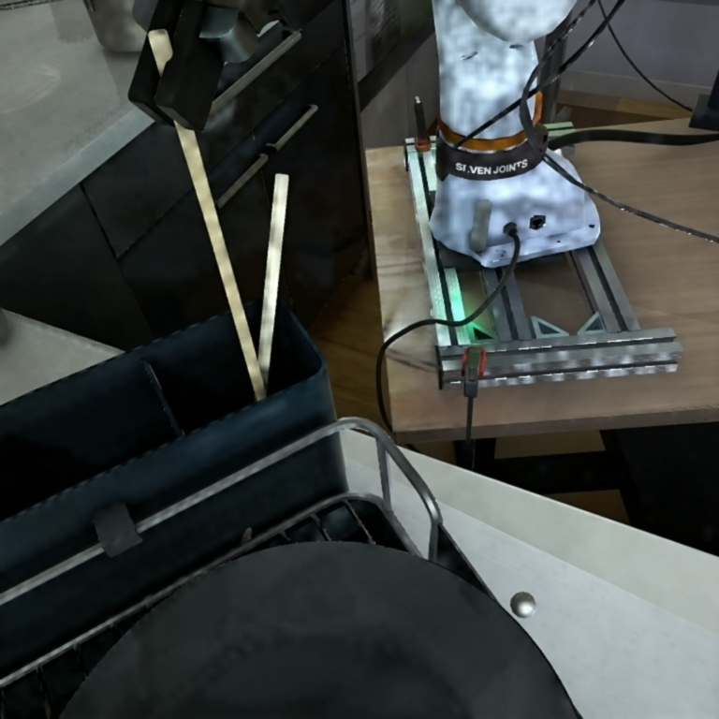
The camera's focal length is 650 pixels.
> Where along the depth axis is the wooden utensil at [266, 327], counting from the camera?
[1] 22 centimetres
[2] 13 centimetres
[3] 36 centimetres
[3] 36 centimetres
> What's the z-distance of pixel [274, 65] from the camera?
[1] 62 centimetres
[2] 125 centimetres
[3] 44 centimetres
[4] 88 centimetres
[2] 125 centimetres
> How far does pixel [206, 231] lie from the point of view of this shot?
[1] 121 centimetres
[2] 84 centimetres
[1] 121 centimetres
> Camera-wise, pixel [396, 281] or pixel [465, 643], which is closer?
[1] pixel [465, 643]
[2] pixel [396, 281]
[1] pixel [465, 643]
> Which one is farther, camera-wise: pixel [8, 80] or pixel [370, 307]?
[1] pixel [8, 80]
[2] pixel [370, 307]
[2] pixel [370, 307]
